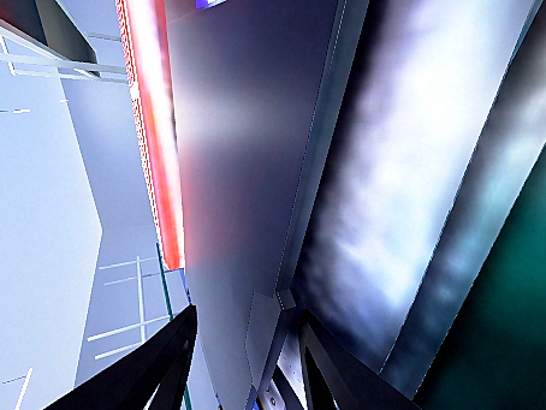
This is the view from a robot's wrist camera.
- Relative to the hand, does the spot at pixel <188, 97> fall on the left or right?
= left
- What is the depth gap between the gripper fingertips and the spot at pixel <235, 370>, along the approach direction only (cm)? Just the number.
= 1.9
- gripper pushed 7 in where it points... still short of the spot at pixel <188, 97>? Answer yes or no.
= no
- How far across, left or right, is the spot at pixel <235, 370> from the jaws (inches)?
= 0.4 left
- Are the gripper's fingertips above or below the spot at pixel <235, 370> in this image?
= above
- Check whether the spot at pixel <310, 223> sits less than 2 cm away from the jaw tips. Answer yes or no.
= no
